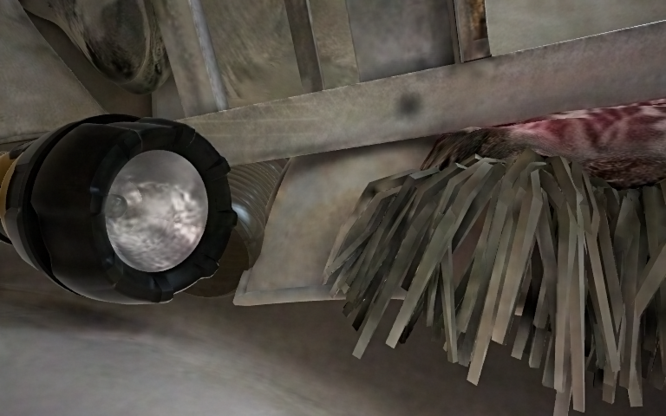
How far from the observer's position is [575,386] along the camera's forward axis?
0.096 m

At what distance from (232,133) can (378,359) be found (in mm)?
144

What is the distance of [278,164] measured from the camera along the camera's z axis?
0.291m

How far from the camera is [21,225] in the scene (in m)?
0.117

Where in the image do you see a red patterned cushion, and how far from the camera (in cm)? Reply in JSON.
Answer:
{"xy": [607, 181], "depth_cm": 11.6}

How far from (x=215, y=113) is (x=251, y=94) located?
50.1 centimetres

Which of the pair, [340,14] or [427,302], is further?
[340,14]

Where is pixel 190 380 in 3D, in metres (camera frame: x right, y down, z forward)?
(-0.038, 0.047, 0.105)

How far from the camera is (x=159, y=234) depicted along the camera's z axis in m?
0.156

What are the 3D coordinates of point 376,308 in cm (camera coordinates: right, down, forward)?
(1.3, 2.9, 11.3)

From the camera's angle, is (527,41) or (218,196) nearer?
(218,196)

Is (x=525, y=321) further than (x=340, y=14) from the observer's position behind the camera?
No

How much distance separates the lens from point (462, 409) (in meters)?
0.174

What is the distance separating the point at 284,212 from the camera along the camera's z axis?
0.202 m

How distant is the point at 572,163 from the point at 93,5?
64.3 cm

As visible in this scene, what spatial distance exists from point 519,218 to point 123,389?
0.107 m

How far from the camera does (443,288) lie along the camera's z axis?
0.367ft

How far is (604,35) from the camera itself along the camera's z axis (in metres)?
0.159
